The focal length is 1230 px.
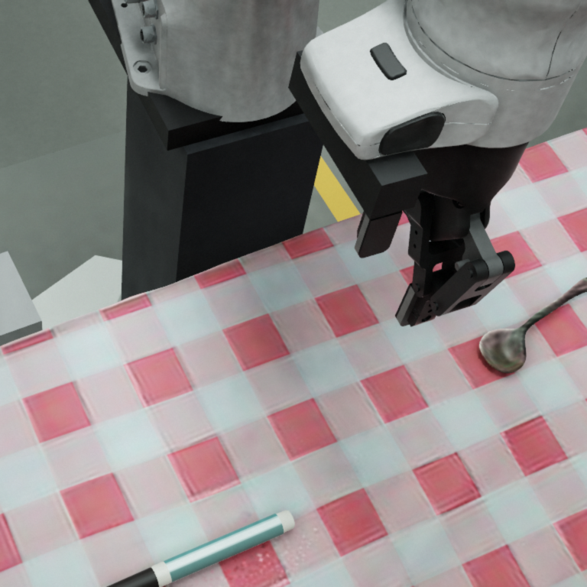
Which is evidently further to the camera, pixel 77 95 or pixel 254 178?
pixel 77 95

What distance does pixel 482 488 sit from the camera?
0.923m

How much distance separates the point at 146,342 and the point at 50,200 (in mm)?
946

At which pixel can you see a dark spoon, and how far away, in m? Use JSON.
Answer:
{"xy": [497, 354], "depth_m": 0.989}

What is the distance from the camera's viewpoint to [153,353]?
0.950 meters

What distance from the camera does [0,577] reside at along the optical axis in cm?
83.7

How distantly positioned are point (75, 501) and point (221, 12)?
0.401 meters

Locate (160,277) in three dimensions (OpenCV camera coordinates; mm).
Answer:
(-138, -16, 1280)

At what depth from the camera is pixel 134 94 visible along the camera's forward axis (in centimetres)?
116.5

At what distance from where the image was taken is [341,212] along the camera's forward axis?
6.261ft

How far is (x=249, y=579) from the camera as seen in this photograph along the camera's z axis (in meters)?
0.860

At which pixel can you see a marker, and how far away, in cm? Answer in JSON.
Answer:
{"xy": [170, 567], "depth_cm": 84.2}

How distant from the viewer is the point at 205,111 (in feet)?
3.487

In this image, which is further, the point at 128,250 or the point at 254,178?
the point at 128,250

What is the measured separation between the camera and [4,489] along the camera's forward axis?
0.873 m

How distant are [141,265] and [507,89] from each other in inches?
32.62

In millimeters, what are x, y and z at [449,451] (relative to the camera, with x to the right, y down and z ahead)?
(119, 120, 937)

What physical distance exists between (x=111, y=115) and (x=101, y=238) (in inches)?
9.54

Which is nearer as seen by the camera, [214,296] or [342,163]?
[342,163]
